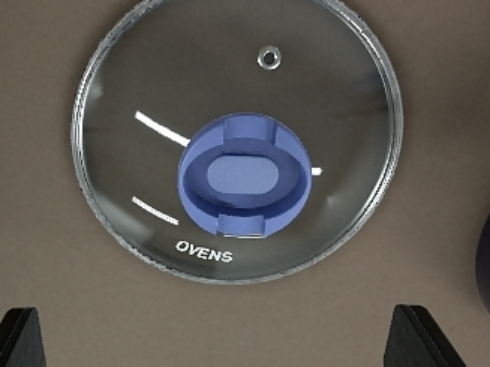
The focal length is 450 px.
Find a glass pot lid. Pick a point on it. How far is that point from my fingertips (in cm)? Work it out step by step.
Where the fingertips would meet: at (212, 300), depth ≈ 12.2 cm
Glass pot lid: at (237, 170), depth ≈ 20.5 cm
Ahead = object depth − fingertip depth = 20.5 − 12.2 = 8.3 cm
Right of the fingertips ≈ 1.5 cm
Down from the fingertips ≈ -3.4 cm
Total distance = √(ahead² + right² + down²) = √(8.3² + 1.5² + (-3.4)²) = 9.1 cm
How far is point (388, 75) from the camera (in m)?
0.221
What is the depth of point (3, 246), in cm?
26.8
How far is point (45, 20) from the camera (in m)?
0.219
